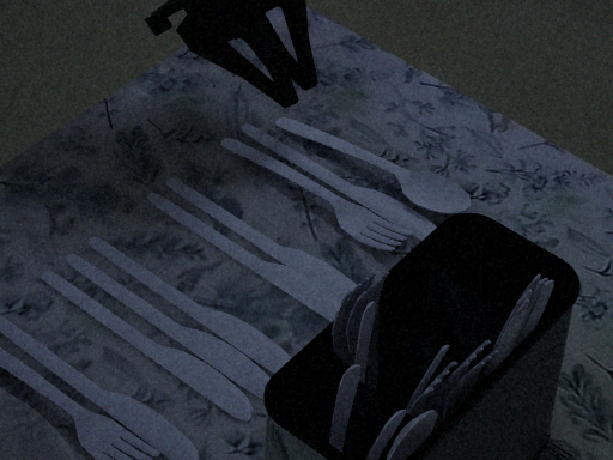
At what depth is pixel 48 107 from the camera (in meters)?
2.247

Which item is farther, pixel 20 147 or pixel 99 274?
pixel 20 147

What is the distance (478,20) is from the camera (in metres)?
2.418

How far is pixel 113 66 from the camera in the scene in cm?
231.4

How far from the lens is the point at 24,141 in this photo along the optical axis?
86.42 inches

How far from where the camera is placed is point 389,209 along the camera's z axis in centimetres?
104.5

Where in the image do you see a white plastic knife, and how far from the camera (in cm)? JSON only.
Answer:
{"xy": [157, 424], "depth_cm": 91.6}

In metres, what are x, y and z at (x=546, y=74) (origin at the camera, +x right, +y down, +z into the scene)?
(0.351, -0.227, 2.334)

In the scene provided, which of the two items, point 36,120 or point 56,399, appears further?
point 36,120

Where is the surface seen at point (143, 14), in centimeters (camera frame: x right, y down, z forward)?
(-24.6, -32.3, 240.0)

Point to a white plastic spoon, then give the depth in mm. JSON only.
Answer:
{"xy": [426, 188], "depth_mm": 1058}

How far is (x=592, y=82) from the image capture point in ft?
7.633

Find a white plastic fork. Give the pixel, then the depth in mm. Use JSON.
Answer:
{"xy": [101, 430], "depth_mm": 910}

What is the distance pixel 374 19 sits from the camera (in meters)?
2.411

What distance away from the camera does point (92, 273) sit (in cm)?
99.6

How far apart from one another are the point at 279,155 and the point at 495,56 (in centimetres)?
133.0

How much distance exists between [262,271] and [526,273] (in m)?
0.204

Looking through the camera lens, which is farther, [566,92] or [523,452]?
[566,92]

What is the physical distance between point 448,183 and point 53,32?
4.631 feet

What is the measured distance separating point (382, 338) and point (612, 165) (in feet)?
4.712
